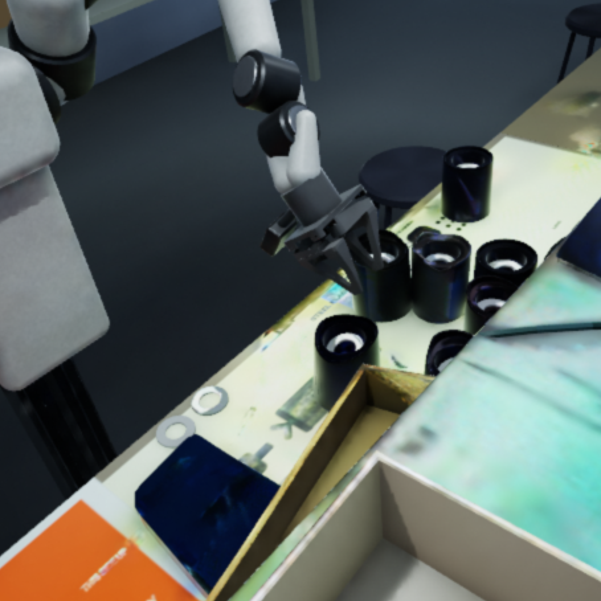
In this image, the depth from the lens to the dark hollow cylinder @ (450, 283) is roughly 1060 mm.
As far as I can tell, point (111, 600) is 812 mm from the camera.
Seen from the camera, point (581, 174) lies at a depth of 1412 mm.
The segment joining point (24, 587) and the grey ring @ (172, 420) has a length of 288 mm.
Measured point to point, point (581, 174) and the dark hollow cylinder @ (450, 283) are 547 mm apart.
